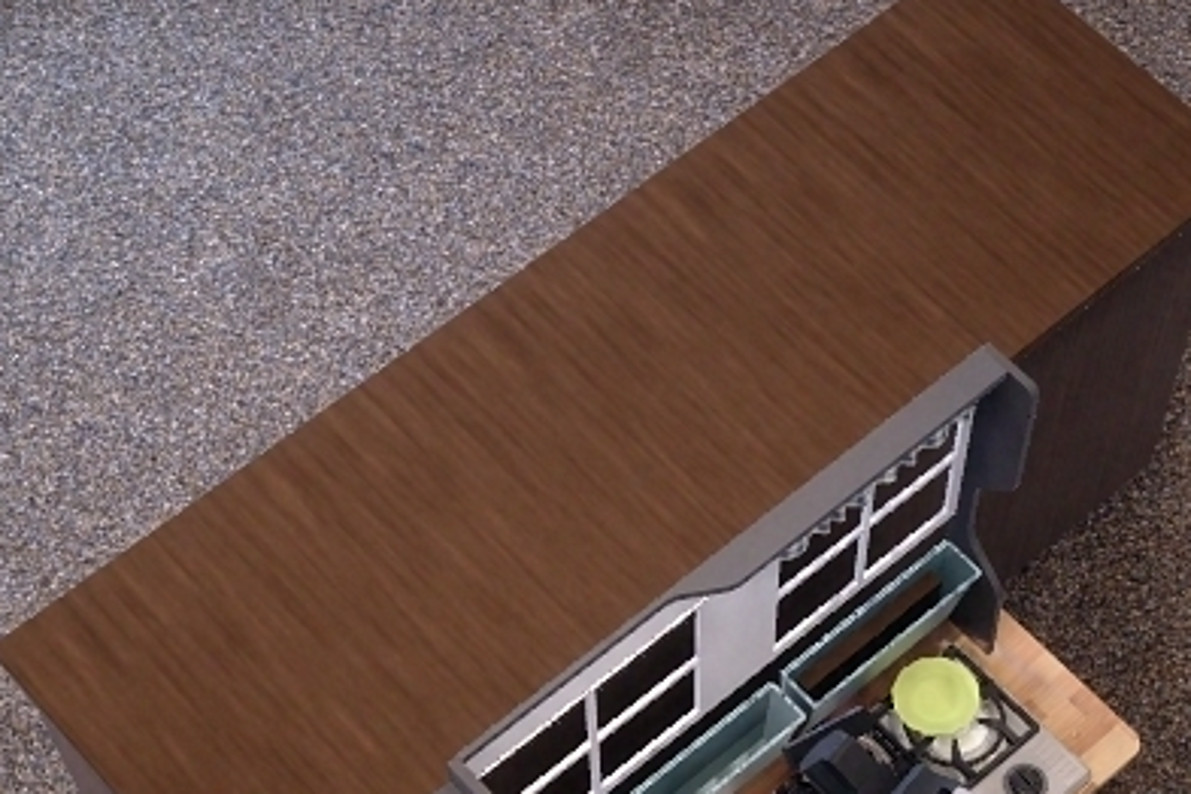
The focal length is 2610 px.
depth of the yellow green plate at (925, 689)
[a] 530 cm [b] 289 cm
b

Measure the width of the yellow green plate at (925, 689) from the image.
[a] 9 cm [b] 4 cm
a

